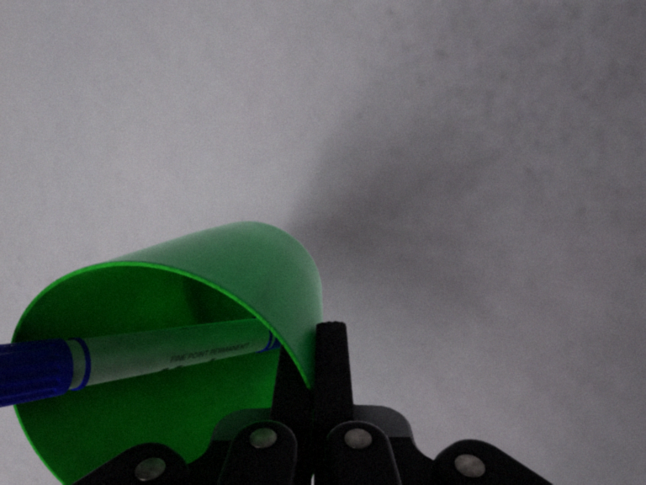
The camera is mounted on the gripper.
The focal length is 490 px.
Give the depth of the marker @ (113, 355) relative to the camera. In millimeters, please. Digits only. 123
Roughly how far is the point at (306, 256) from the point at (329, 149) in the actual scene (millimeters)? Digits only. 68
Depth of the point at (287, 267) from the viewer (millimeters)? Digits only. 139
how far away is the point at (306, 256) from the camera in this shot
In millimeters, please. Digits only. 169
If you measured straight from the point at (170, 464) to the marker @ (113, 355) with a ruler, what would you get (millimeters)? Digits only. 50
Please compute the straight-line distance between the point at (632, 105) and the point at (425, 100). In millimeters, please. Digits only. 81
